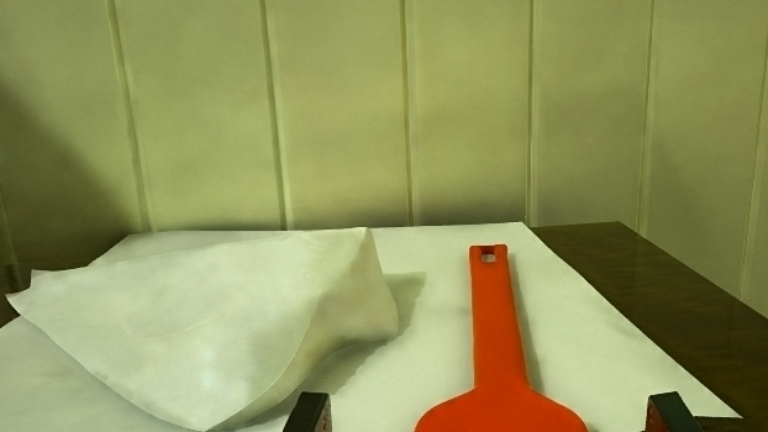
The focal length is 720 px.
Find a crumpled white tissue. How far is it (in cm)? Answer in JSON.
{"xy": [142, 327], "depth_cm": 30.0}
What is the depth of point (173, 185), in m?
0.451
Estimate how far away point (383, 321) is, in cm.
31.1
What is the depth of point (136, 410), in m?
0.260
